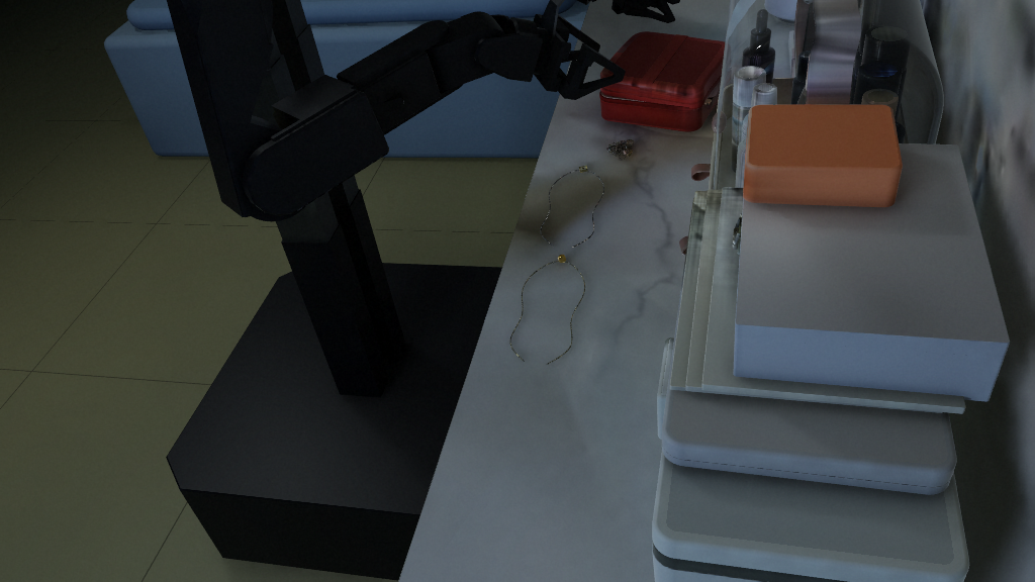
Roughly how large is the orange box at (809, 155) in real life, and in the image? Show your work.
Real span ≈ 9.5 cm
Edges: (745, 155), (900, 155)
Span in pixels = 900 - 745 = 155 px
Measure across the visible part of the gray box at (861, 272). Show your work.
Real span ≈ 14.2 cm
Edges: (739, 272), (992, 272)
Span in pixels = 992 - 739 = 253 px
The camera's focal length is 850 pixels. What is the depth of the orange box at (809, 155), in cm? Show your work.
Distance from the camera = focal length * real span / span in pixels = 850 * 9.5 / 155 = 52.1 cm
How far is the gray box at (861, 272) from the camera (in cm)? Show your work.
Distance from the camera = focal length * real span / span in pixels = 850 * 14.2 / 253 = 47.7 cm
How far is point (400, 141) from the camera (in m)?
2.557
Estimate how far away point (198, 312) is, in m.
2.165
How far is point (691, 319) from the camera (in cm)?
56.3
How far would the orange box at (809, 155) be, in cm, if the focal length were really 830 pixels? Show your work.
Distance from the camera = focal length * real span / span in pixels = 830 * 9.5 / 155 = 50.9 cm
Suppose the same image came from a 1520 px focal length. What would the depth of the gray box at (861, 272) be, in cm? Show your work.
Distance from the camera = focal length * real span / span in pixels = 1520 * 14.2 / 253 = 85.3 cm
